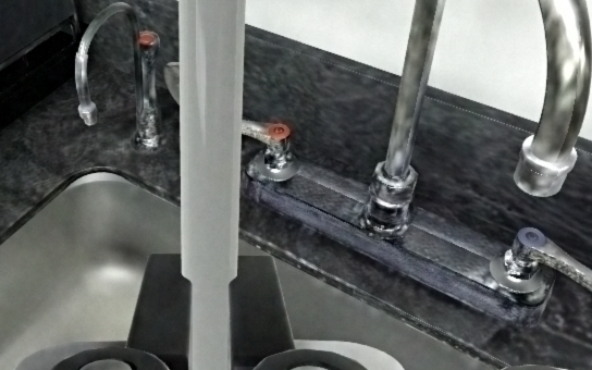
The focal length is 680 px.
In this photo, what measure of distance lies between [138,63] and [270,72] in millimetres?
116

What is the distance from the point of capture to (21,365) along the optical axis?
71 millimetres

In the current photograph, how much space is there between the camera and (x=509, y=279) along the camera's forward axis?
51.3cm

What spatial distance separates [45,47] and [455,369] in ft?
1.718

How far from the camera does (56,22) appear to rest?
0.646m

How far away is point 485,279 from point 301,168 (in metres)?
0.170

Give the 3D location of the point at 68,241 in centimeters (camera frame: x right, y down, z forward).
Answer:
(-22.2, 5.5, 64.5)

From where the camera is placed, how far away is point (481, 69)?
1.699 feet

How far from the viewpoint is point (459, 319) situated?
52.0cm

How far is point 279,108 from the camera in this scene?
0.630 metres

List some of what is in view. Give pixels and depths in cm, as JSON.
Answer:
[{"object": "faucet handle", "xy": [271, 132], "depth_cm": 55.7}]

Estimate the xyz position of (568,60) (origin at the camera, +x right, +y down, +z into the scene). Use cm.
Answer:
(11.1, -5.2, 30.0)

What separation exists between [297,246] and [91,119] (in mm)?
193

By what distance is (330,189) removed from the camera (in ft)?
1.872

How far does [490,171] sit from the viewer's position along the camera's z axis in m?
0.555
